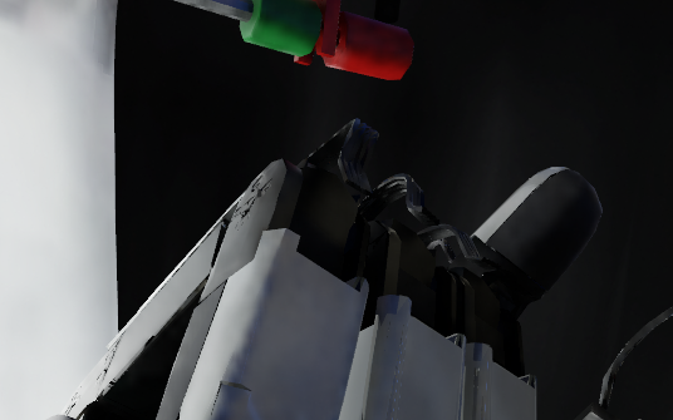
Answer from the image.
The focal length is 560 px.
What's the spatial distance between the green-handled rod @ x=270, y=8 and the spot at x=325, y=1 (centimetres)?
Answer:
That's roughly 2.2 cm.
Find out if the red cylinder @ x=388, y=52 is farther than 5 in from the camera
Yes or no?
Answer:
Yes
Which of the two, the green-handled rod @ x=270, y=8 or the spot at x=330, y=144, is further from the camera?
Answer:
The green-handled rod @ x=270, y=8 is further away.
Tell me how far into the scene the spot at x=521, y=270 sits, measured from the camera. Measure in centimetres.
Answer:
12.8 cm from the camera.
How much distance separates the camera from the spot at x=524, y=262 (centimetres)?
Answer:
Somewhere near 12.5 cm.
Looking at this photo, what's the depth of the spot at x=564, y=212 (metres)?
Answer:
About 0.124 m from the camera.
